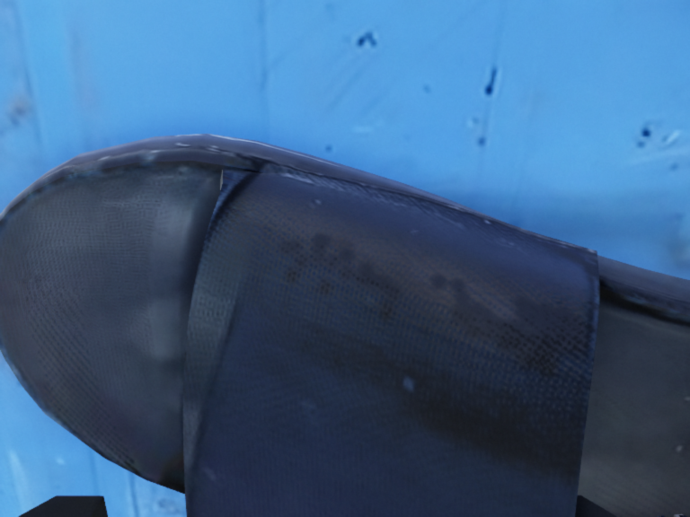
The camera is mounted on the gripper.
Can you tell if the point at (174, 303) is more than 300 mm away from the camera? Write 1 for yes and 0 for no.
0
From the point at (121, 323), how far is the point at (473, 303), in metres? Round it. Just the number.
0.09
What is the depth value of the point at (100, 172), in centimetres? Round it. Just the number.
14
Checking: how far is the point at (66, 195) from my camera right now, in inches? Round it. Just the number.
6
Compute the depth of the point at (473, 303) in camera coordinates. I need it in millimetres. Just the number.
121
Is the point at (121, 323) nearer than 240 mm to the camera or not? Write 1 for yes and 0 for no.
1
